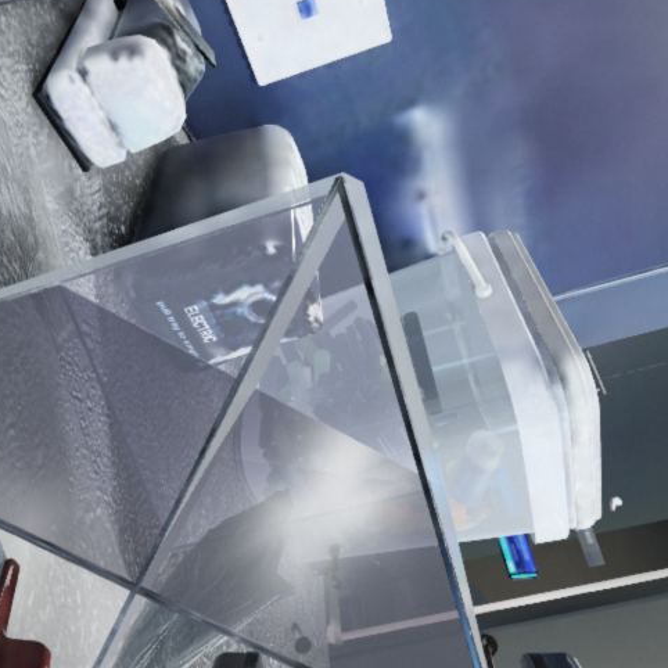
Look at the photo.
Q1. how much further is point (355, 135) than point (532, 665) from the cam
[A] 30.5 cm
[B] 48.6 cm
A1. [B]

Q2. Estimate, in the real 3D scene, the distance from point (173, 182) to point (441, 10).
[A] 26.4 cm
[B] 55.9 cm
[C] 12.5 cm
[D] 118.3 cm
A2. [A]

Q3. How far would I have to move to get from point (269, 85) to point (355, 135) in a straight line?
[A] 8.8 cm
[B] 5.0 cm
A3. [A]

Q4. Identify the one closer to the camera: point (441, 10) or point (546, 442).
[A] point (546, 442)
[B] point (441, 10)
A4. [A]

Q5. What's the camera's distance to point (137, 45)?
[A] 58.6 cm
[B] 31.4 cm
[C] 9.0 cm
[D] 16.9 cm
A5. [B]

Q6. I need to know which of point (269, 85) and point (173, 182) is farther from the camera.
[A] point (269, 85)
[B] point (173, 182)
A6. [A]

